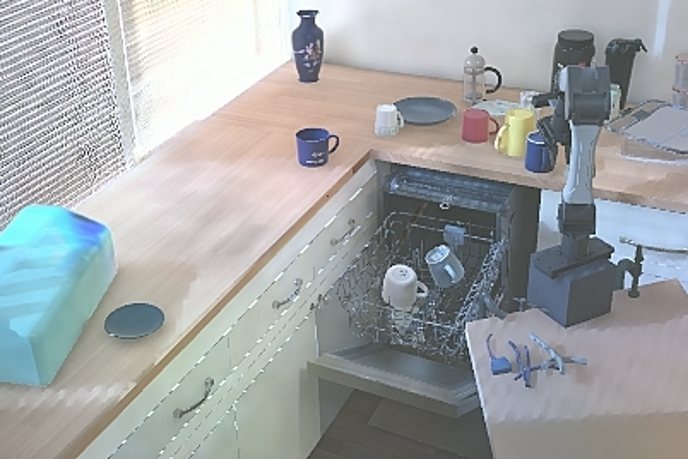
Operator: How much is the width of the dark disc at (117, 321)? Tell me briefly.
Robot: 14 centimetres wide.
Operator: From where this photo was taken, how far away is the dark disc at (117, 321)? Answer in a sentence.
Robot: It's roughly 210 centimetres from the lens.
